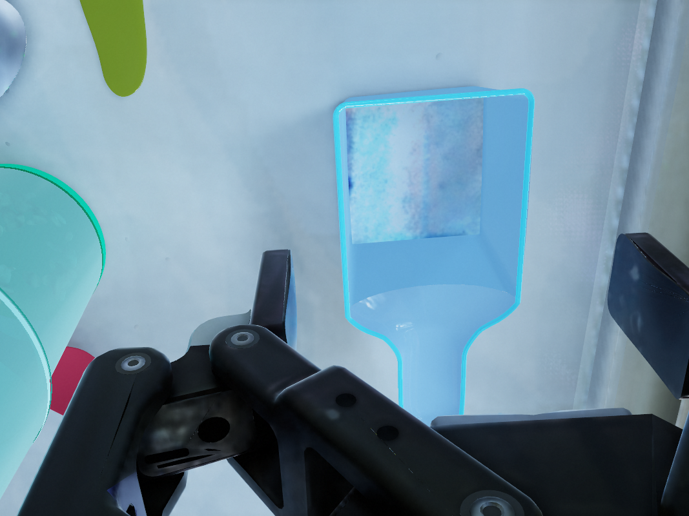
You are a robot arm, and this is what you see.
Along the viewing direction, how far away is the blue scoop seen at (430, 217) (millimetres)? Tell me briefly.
The blue scoop seen at (430, 217) sits 253 mm from the camera.

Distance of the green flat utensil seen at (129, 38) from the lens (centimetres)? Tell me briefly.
Along the camera's viewing axis, the green flat utensil seen at (129, 38) is 22.2 cm out.

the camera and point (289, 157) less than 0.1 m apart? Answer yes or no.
No.

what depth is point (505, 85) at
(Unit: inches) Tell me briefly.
Looking through the camera, point (505, 85) is about 9.4 in away.

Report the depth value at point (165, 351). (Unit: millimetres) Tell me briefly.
The range from the camera to point (165, 351) is 284 mm.

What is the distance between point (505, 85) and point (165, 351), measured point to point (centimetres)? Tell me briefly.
The Euclidean distance from point (505, 85) to point (165, 351) measures 17.3 cm.

